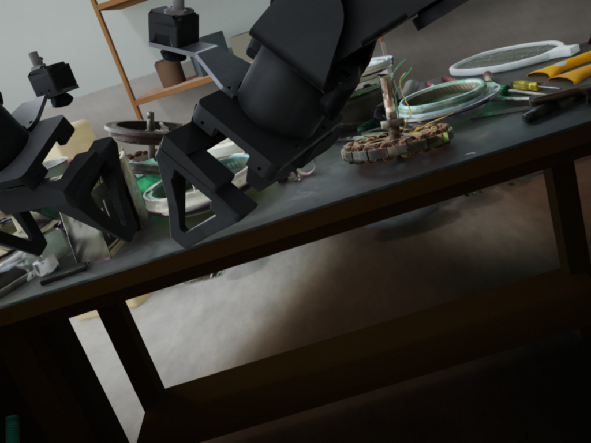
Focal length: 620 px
Point (420, 94) — depth?
A) 113.4 centimeters B) 166.7 centimeters
A
closer to camera: the orange-yellow plastic handle at (551, 72) or the dark flat slab at (66, 265)?
A) the orange-yellow plastic handle B) the dark flat slab
B
Depth reading at the copper wound rotor at (372, 146)?
A) 40.2 centimeters B) 87.7 centimeters
B
How far back from the lens is point (517, 49)?
A) 30.6 centimeters B) 143.8 centimeters C) 14.1 centimeters D) 66.4 centimeters
B
